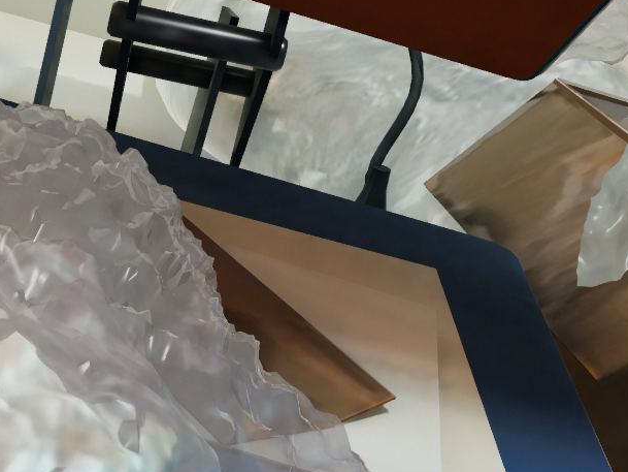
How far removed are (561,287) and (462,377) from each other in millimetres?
167

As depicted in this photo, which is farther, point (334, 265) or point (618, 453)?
point (618, 453)

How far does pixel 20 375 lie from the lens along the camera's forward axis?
343 millimetres

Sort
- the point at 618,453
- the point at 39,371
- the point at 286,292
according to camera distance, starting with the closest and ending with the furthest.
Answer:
1. the point at 39,371
2. the point at 286,292
3. the point at 618,453

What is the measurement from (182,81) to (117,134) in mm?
136

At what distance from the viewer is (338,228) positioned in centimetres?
62.4

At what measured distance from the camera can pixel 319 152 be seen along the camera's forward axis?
91.1 cm

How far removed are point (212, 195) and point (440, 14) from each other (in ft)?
0.452

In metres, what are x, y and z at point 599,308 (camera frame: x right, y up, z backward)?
(0.132, -0.034, -0.607)

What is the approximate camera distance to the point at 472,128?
0.889 m

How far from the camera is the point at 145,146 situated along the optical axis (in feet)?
2.155

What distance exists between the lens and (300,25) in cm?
95.9

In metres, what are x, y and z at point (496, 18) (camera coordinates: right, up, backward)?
(0.085, 0.101, -0.612)

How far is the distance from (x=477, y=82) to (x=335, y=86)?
0.319ft

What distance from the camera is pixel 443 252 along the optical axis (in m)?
0.639

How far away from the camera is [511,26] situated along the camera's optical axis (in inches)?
24.25

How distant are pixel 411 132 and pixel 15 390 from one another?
584mm

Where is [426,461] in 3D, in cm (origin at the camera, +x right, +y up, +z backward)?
(3.6, -7.2, -41.6)

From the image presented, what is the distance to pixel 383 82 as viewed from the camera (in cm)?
90.0

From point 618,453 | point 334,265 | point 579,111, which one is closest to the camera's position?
point 334,265

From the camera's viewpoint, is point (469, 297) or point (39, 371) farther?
point (469, 297)

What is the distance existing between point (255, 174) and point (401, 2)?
4.64 inches

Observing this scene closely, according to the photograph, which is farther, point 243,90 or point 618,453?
point 243,90
